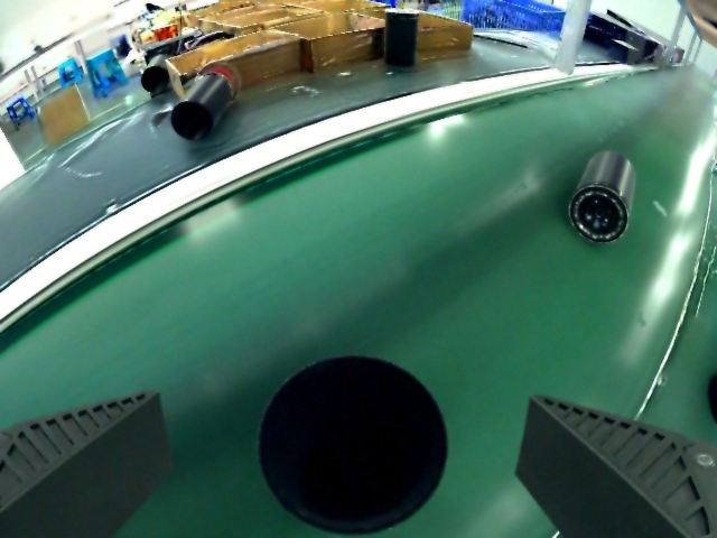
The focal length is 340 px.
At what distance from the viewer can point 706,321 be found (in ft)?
0.71

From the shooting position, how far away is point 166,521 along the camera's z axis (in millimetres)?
143

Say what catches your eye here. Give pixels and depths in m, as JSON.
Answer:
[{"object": "cardboard box", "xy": [234, 24], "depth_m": 0.649}, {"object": "white rail", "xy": [78, 253], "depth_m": 0.267}, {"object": "black cylinder", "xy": [340, 417], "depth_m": 0.181}]

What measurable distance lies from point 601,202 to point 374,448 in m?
0.28

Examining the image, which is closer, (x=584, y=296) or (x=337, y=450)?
(x=337, y=450)

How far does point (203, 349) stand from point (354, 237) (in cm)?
15.0

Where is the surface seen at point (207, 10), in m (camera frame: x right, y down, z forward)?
(-0.595, -1.019, 0.968)

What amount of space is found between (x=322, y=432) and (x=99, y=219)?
34.2cm

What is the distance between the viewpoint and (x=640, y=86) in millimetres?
702

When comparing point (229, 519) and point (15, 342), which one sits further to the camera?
point (15, 342)

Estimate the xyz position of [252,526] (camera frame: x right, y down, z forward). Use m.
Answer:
(-0.061, 0.148, 0.148)

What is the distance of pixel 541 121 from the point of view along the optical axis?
43.3 centimetres

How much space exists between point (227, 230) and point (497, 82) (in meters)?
0.52

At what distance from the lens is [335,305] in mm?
241

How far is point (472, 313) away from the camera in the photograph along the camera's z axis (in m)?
0.24

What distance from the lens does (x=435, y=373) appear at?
0.21 metres

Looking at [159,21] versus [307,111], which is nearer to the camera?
[307,111]

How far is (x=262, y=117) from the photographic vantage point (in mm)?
423
